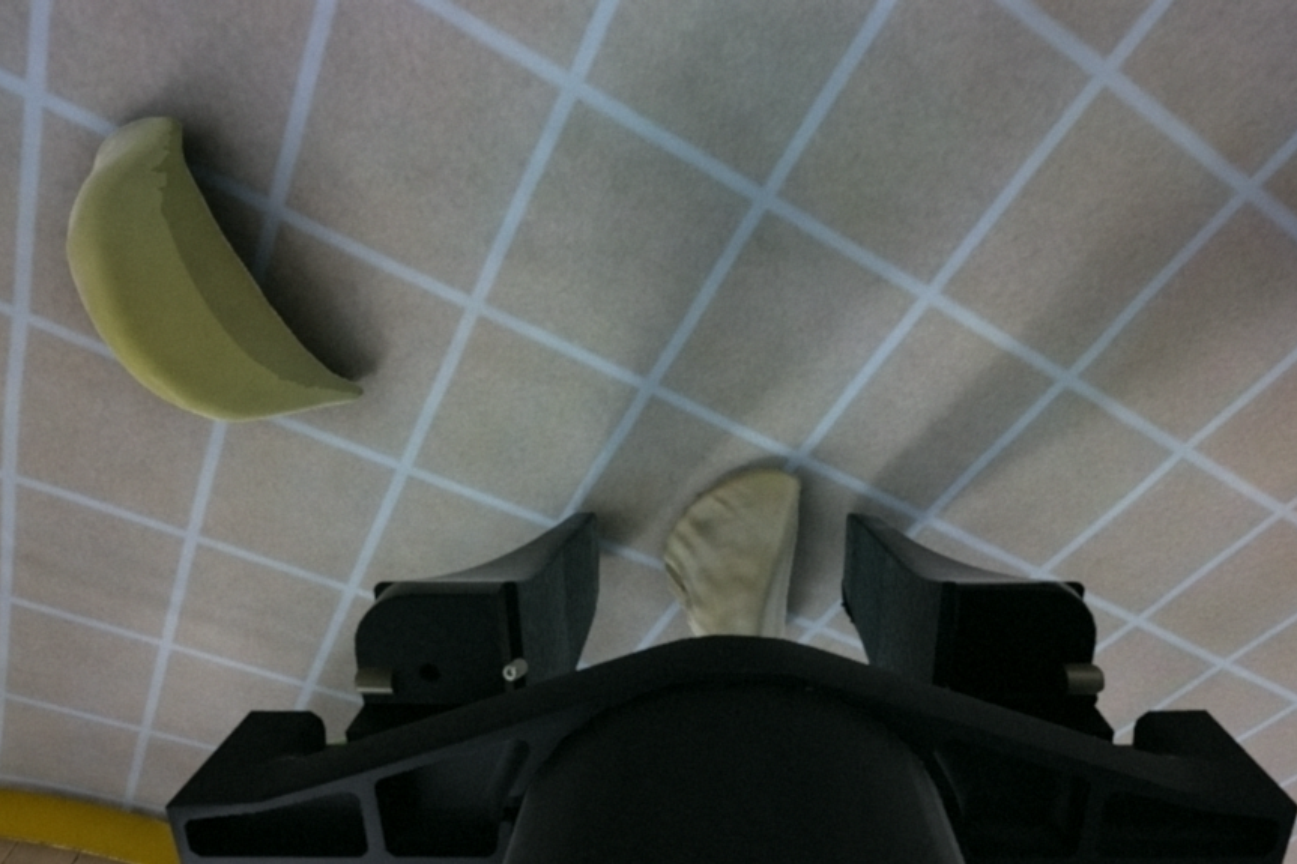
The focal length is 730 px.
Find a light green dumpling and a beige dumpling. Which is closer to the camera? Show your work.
Light green dumpling: pixel (206, 323), depth ≈ 12.7 cm
Beige dumpling: pixel (728, 579), depth ≈ 16.4 cm
Depths: 12.7 < 16.4
Answer: light green dumpling
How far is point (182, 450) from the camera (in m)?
0.166
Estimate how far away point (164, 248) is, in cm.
12.1
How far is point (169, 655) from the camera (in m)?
0.207
